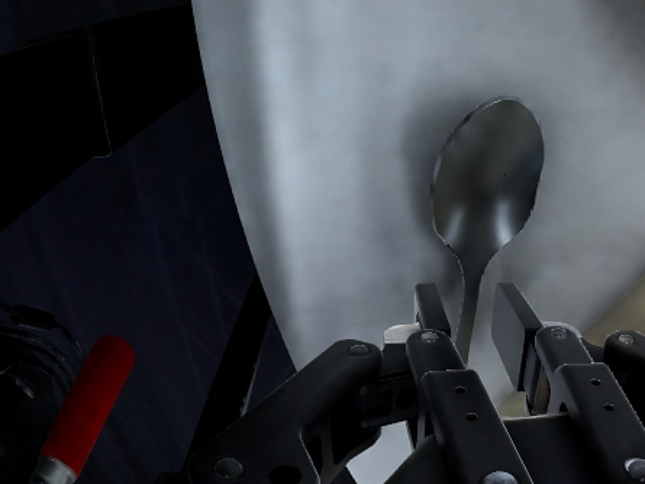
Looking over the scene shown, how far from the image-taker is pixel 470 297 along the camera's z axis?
6.72 inches

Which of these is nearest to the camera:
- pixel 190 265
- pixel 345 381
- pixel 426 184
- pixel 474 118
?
pixel 345 381

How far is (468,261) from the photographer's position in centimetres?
16.7

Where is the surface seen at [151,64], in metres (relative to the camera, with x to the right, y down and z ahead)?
(-0.120, -0.122, 0.318)

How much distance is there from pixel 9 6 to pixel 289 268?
40.94 inches

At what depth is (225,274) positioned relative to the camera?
1.091 meters

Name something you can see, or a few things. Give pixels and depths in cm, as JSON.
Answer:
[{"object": "silver spoon", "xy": [473, 183], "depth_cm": 15.5}]

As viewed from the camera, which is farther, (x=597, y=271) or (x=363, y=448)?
(x=597, y=271)

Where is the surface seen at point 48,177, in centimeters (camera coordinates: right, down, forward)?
(-13.3, -3.1, 21.6)

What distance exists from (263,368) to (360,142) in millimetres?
1133

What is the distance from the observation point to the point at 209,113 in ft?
3.010

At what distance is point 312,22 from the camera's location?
5.44 inches

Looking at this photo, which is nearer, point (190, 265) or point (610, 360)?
point (610, 360)

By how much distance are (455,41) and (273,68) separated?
2.19 inches

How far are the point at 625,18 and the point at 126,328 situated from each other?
4.126 feet

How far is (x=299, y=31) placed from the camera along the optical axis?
0.140 metres

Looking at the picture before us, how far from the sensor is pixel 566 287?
175mm

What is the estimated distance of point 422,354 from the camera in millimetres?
115
